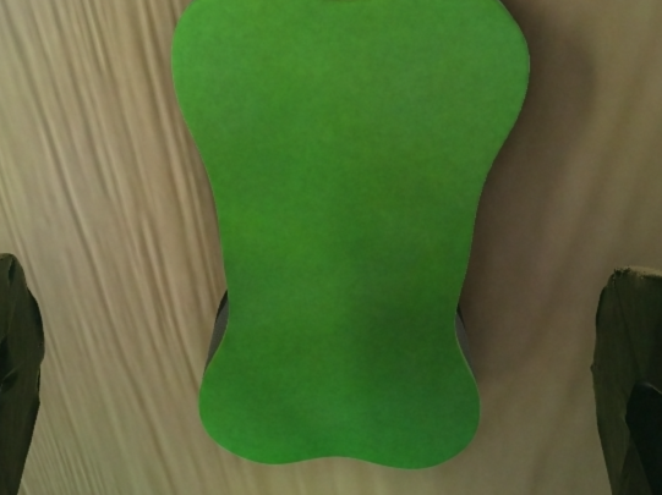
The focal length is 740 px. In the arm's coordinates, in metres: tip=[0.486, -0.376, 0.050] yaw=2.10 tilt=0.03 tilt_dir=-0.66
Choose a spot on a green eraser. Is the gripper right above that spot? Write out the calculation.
Green eraser: at (393, 149)
Where the gripper would land: (319, 263)
Error right in the picture ≈ 0.009 m
Error up in the picture ≈ 0.016 m
Picture right, in the arm's axes = (cos(yaw), sin(yaw)) = (cos(2.10), sin(2.10)) = (-0.505, 0.863)
Picture up, in the arm's axes = (-sin(yaw), cos(yaw)) = (-0.863, -0.505)
Move = error right * picture right + error up * picture up = 0.009 * (-0.505, 0.863) + 0.016 * (-0.863, -0.505) = (-0.018, 0.000) m
New position = tip + move = (0.486, -0.376) + (-0.018, 0.000) = (0.468, -0.376) m
Length of the move = sqrt((-0.018)^2 + 0.000^2) = 0.018 m
Lined up (within 0.02 m)? 0.018 < 0.02, so yes
